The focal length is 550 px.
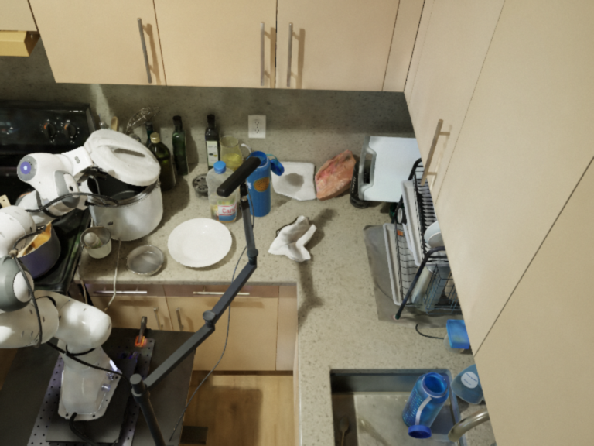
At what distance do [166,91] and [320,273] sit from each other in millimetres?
893

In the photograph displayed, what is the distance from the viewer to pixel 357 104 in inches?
83.43

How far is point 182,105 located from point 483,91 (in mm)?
1315

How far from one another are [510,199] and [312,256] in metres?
1.120

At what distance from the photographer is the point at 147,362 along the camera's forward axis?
5.962ft

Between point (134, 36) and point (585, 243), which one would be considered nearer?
point (585, 243)

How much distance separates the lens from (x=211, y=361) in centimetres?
244.8

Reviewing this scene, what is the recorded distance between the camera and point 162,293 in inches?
80.44

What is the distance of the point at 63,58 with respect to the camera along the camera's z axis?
162.0cm

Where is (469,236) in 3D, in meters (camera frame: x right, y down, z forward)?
(0.364, 0.029, 1.155)

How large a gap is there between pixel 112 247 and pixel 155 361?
460 millimetres

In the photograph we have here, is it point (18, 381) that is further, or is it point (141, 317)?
point (141, 317)

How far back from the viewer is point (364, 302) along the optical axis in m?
1.898

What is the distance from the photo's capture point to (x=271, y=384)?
8.451 ft

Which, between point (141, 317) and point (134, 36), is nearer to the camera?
point (134, 36)

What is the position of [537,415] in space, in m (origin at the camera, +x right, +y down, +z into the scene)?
(0.376, 0.300, 0.852)

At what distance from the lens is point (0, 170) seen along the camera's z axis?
2.161 m
